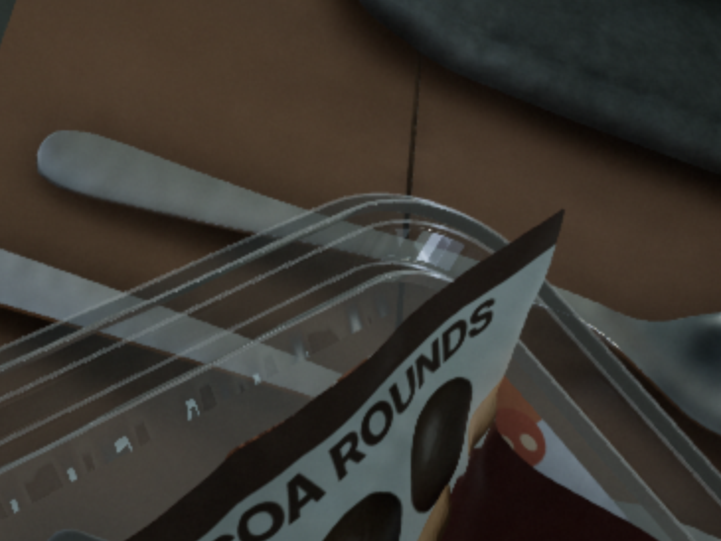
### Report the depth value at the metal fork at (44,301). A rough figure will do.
0.23 m

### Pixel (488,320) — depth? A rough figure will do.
0.18 m

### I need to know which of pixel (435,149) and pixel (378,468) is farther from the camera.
pixel (435,149)

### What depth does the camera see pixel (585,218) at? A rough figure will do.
0.30 m

